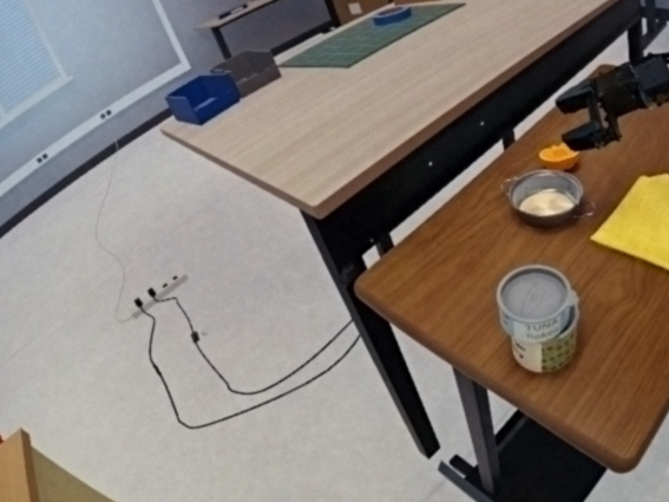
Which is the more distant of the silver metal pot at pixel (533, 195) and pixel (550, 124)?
pixel (550, 124)
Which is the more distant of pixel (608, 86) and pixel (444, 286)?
pixel (444, 286)
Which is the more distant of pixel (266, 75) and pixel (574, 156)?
pixel (266, 75)
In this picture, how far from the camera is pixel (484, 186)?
63.0 centimeters
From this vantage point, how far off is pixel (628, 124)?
61.6 centimeters
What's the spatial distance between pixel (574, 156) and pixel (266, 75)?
71.1 centimeters
